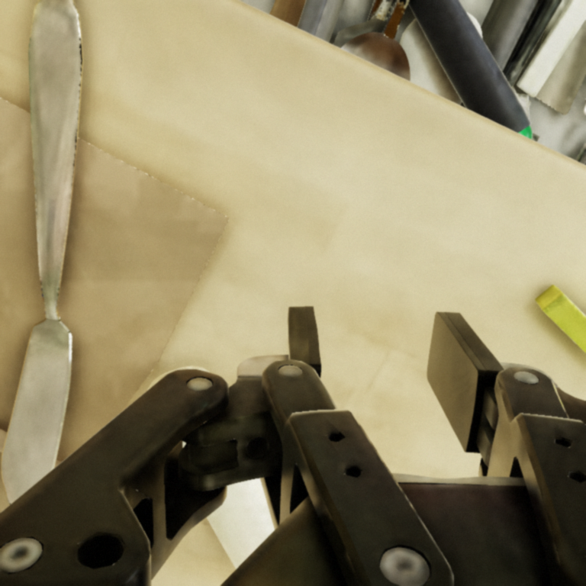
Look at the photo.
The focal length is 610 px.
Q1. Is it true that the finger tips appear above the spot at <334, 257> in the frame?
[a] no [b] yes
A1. a

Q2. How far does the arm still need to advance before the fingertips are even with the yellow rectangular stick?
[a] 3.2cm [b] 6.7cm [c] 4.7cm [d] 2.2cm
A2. c

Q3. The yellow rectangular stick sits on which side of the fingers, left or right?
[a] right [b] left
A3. a

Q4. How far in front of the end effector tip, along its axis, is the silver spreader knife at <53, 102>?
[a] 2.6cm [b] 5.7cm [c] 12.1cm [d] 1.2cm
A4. b

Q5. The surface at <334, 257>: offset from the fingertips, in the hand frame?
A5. Left: 0.5cm; up: 0.6cm; forward: 6.0cm

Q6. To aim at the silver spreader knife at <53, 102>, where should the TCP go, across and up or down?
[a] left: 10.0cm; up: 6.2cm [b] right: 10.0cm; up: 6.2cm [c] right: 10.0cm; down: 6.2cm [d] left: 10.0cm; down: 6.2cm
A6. a

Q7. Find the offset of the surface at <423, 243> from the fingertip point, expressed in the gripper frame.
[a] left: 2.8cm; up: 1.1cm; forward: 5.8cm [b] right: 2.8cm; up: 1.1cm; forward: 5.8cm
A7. b

